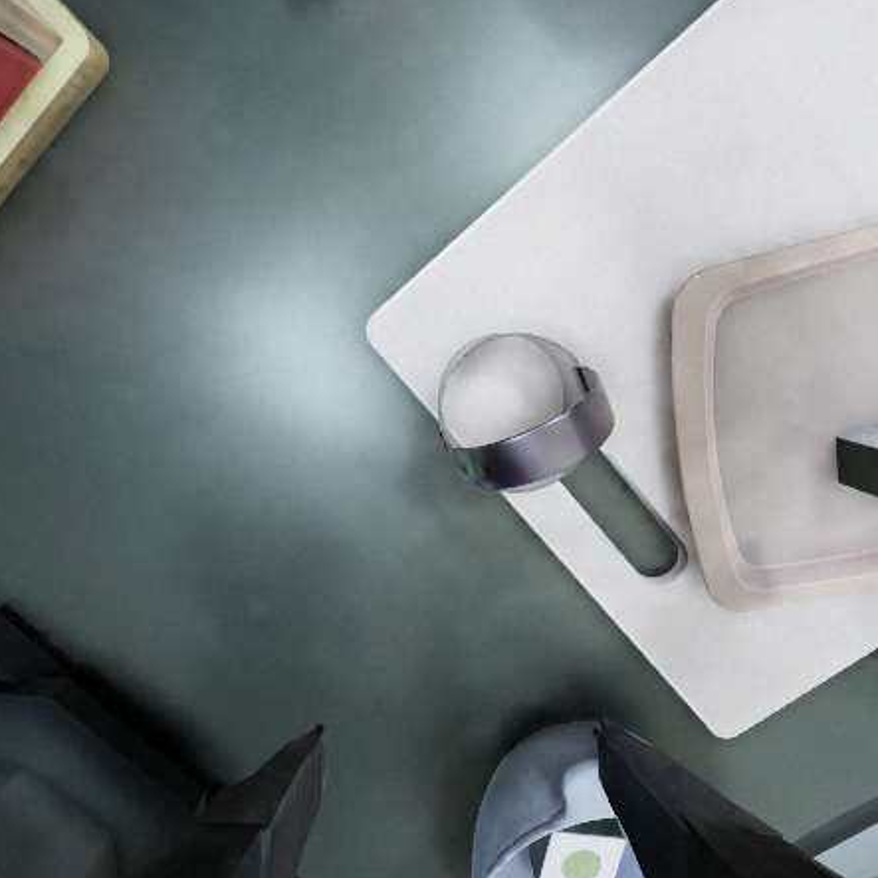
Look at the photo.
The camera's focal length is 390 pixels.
Q1. Before the grasp: does the grey cylinder at column 585, row 389 fit within a 7 cm grip aperture? Return a boolean.
A1. True

